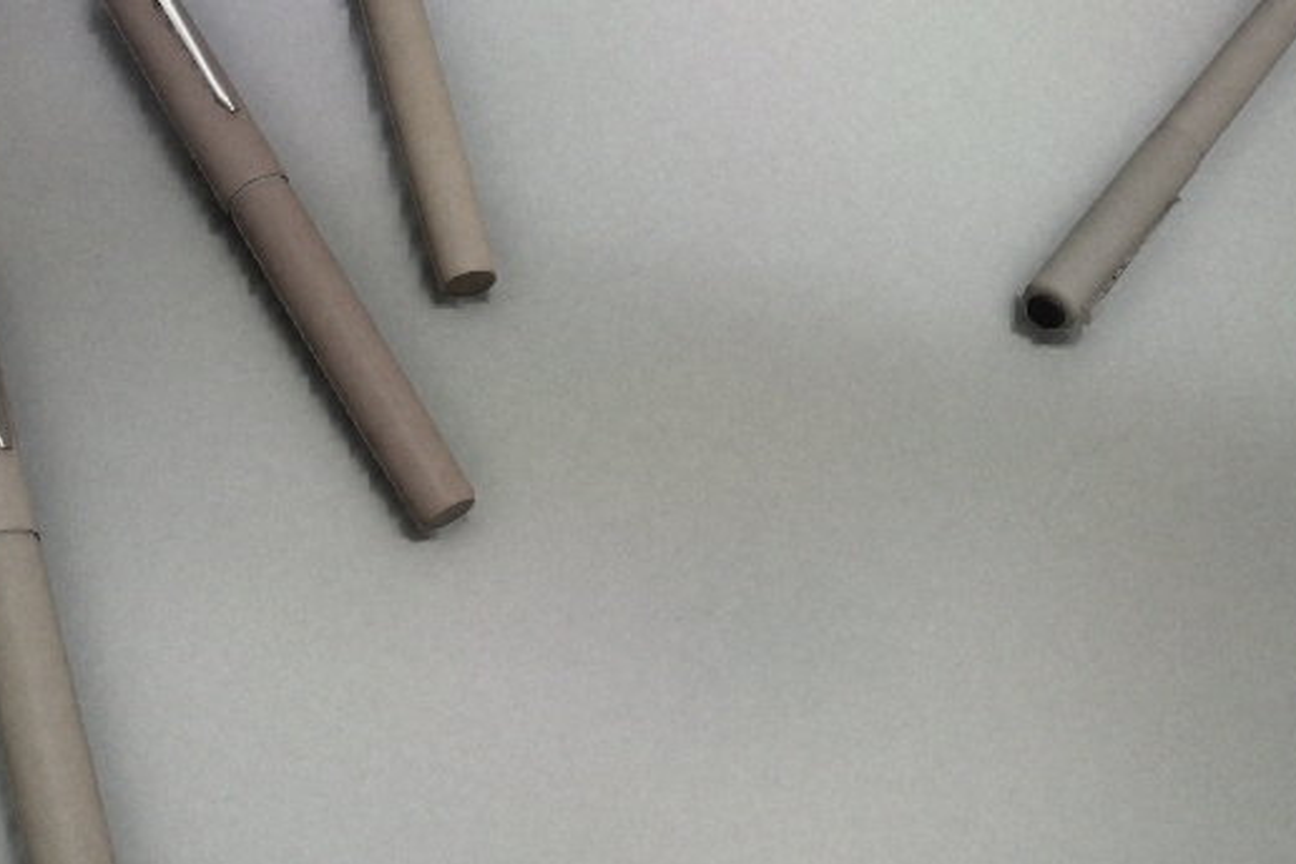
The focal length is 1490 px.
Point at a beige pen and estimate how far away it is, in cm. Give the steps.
Position in the image: (450, 249)
Edge pixels: (400, 153), (461, 136)
Span in pixels = √((461 - 400)² + (153 - 136)²) = 63 px
Physical span ≈ 1.3 cm
Distance = focal length · physical span / span in pixels = 1490 · 1.3 / 63 = 30.7 cm
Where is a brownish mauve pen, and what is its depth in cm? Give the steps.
Position in the image: (280, 247)
Edge pixels: (251, 183), (454, 521)
Span in pixels = √((454 - 251)² + (521 - 183)²) = 394 px
Physical span ≈ 7.8 cm
Distance = focal length · physical span / span in pixels = 1490 · 7.8 / 394 = 29.5 cm
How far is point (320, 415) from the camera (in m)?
0.290
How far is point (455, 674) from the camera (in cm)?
27.5
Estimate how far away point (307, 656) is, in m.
0.270
